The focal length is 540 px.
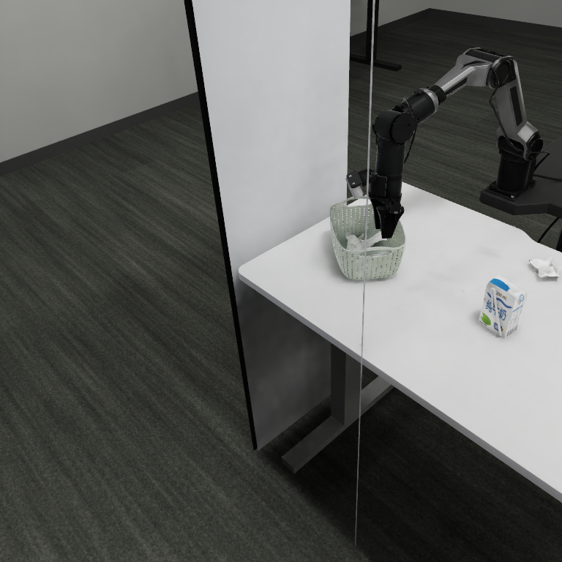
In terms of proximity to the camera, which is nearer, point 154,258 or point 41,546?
point 41,546

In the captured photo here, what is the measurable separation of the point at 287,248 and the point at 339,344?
13.38 inches

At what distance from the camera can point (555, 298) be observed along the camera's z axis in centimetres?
112.9

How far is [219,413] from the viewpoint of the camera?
6.151ft

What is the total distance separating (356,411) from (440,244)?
72.5cm

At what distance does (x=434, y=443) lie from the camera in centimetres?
173.4

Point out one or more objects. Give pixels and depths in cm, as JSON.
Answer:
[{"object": "white crumpled tissue", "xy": [546, 269], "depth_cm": 117.2}]

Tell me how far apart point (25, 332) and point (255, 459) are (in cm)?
117.5

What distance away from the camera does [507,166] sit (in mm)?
1362

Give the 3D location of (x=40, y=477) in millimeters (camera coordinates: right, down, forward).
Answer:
(-765, 625, 1722)

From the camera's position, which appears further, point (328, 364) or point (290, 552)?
point (328, 364)

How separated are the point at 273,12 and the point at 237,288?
1.993 feet

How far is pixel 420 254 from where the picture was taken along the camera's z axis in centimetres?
127.7

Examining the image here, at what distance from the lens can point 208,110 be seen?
40.88 inches

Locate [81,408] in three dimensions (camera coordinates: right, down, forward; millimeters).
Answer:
(-710, 455, 1928)

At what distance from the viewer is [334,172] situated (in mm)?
1360

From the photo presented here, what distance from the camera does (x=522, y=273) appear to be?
120.0 cm

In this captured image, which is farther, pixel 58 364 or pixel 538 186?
pixel 58 364
